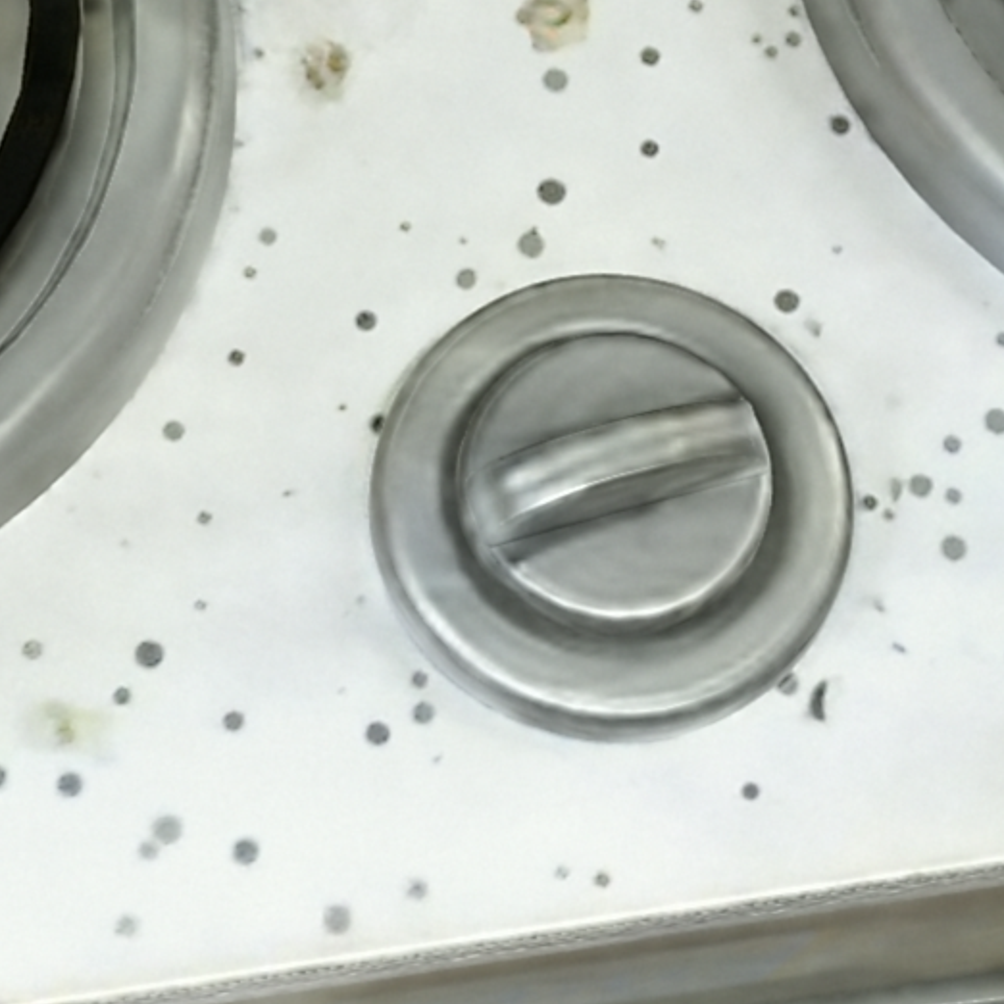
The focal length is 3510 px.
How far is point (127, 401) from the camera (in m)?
0.39
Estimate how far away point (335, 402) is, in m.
0.39
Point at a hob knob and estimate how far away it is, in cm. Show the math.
Position in the image: (587, 456)
Endpoints: (469, 426), (759, 542)
Span in pixels = sqrt((759 - 469)^2 + (542 - 426)^2) = 312 px
Actual span: about 3.4 cm
Depth = focal length * actual span / span in pixels = 3510 * 3.4 / 312 = 38.2 cm
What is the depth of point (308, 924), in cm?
37.3
